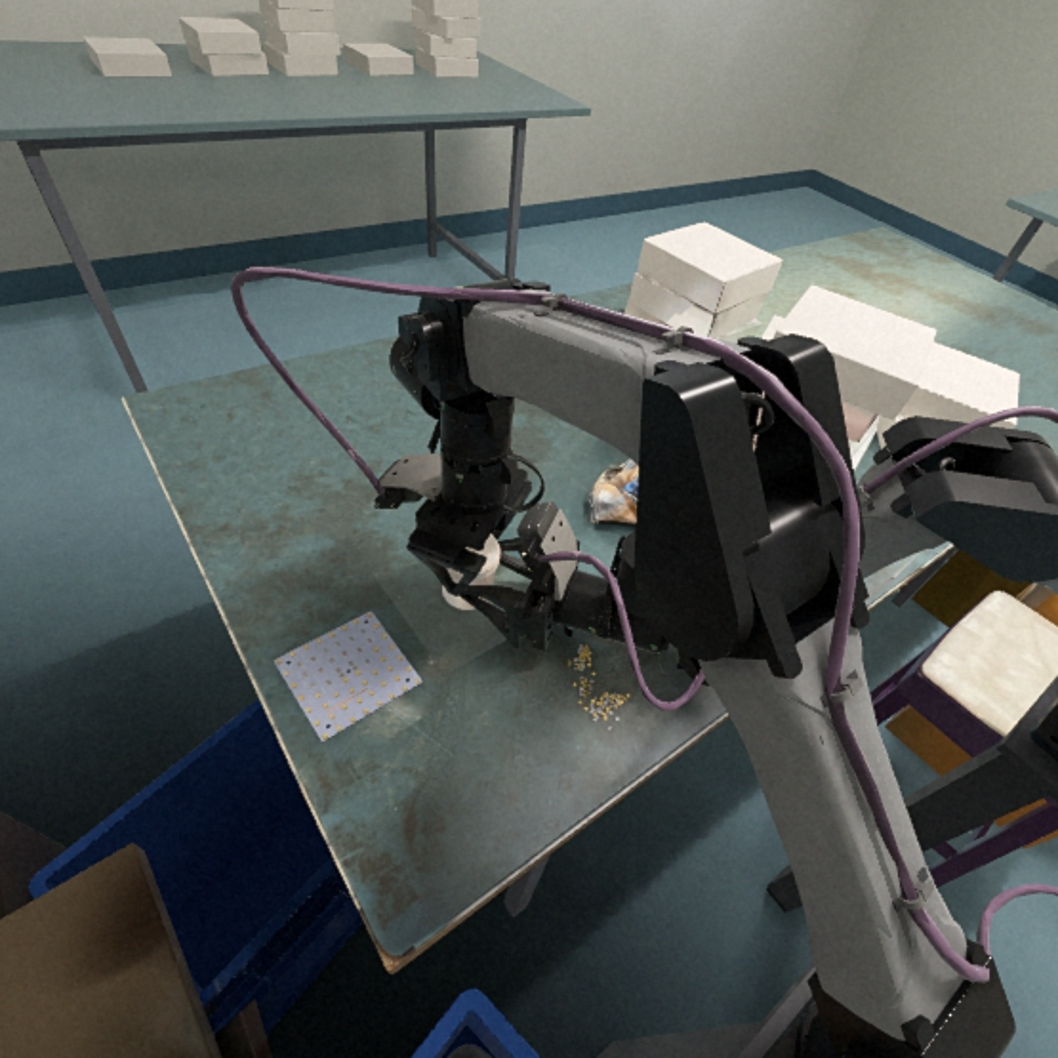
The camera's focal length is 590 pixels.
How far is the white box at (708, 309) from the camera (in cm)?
102.9
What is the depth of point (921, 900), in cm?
26.6
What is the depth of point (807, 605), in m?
0.288
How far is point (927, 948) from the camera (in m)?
0.277
